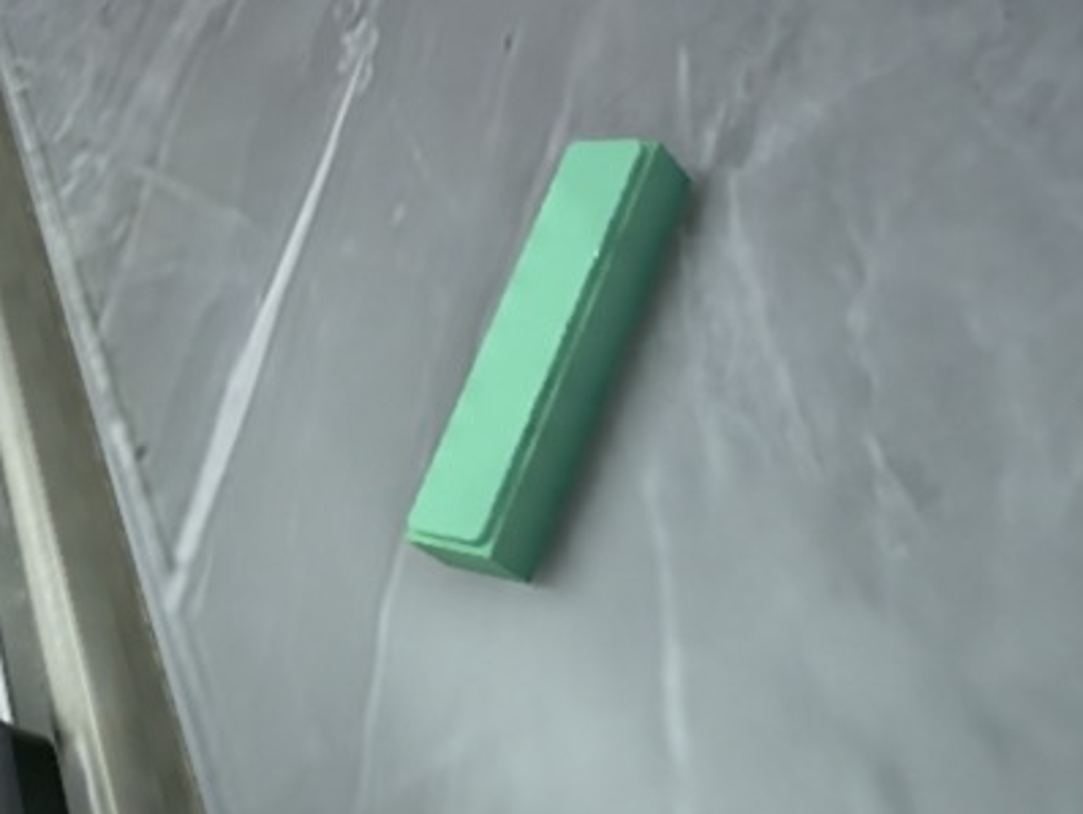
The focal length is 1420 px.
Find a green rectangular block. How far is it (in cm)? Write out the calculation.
Pixel: (583, 259)
Edge pixels: (462, 568), (634, 139)
Size in pixels = √((634 - 462)² + (568 - 139)²) = 462 px
Physical size ≈ 6.4 cm
Depth = focal length × physical size / size in pixels = 1420 × 6.4 / 462 = 19.7 cm
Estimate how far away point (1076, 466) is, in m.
0.15
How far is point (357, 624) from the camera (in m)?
0.20
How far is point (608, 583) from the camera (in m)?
0.18
